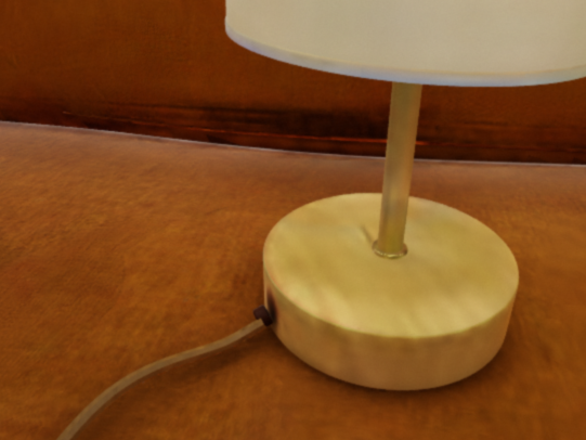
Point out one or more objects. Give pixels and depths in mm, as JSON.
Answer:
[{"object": "white table lamp", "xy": [326, 268], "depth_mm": 238}, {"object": "lamp cord", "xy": [160, 364], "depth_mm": 210}]

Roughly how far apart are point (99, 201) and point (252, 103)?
16.1cm

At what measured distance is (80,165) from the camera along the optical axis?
41.2cm

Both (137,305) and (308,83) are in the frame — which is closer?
(137,305)

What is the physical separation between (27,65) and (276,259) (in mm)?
385

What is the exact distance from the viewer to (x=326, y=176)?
0.404 metres

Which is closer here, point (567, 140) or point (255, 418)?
point (255, 418)

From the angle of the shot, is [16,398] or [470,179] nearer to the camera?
[16,398]

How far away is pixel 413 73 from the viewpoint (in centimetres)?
14.1

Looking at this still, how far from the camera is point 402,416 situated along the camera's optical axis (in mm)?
207

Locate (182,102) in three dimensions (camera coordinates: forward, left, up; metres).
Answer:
(0.462, 0.099, 0.106)

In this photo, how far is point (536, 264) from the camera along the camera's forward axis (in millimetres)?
292

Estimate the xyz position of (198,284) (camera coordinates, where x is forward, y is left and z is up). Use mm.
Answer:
(280, 51, -35)

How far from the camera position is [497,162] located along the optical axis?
464mm

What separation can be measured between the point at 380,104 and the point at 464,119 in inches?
2.72

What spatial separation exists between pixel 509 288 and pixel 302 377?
0.320ft

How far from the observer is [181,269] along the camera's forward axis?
292 mm

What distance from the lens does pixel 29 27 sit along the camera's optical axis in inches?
18.59
